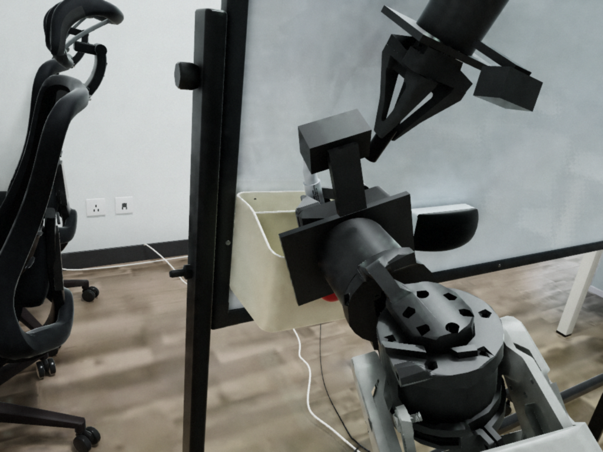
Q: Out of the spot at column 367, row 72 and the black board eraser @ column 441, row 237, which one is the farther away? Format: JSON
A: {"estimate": "black board eraser @ column 441, row 237"}
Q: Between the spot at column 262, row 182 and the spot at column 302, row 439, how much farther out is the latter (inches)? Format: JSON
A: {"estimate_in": 36.7}
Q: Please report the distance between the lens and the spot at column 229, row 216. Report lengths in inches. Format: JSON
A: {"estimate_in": 18.2}
